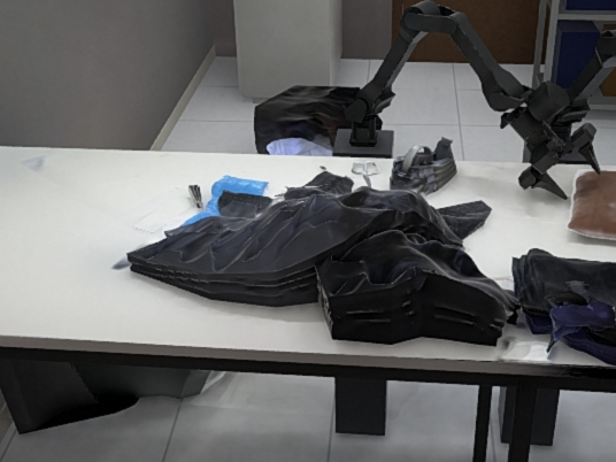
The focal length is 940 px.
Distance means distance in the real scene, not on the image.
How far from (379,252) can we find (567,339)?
13.43 inches

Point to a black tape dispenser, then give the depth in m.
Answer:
(445, 168), 2.066 m

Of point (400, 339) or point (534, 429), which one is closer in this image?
point (400, 339)

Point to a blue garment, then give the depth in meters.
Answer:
(256, 186), 2.039 meters

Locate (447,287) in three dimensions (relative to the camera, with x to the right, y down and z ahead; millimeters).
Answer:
(225, 92, 1511)

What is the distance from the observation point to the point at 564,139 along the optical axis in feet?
7.113

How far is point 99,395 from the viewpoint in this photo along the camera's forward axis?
2.773 meters

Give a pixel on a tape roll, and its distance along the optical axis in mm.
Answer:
[413,156], 1990 mm

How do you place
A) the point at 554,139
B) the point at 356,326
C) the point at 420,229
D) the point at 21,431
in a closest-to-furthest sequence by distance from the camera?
1. the point at 356,326
2. the point at 420,229
3. the point at 554,139
4. the point at 21,431

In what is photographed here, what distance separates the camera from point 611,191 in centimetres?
190.9

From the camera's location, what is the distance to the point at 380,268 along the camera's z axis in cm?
157.3

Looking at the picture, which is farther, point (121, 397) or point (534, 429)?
point (121, 397)

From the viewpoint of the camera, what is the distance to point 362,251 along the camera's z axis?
5.308ft

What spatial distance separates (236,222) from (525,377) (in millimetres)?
621

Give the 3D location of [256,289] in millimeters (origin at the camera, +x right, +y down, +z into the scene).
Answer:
(-90, 102, 1655)

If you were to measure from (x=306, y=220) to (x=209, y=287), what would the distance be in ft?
0.691

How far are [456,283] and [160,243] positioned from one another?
0.586m

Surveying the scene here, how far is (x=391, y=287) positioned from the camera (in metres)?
1.492

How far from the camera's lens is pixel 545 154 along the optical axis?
1883mm

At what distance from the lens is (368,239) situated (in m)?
1.649
